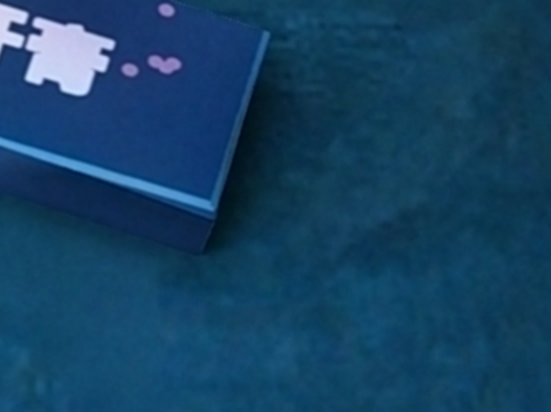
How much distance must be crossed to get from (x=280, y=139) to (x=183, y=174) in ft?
0.18

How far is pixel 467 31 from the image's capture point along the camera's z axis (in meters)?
0.28

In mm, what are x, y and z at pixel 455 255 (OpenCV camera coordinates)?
(53, 15, 264)

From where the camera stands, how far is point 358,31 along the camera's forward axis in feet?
0.91

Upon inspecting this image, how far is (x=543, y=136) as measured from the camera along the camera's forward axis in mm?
279

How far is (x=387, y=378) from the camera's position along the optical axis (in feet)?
0.82

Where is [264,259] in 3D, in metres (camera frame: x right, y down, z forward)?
(-0.003, 0.015, 0.253)

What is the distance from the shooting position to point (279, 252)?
0.834ft

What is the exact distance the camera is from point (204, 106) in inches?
8.74

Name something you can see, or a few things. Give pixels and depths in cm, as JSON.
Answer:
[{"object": "dark blue small box", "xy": [15, 100], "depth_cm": 21.4}]

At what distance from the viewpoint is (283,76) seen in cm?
26.9

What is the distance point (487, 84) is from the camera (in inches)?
11.04
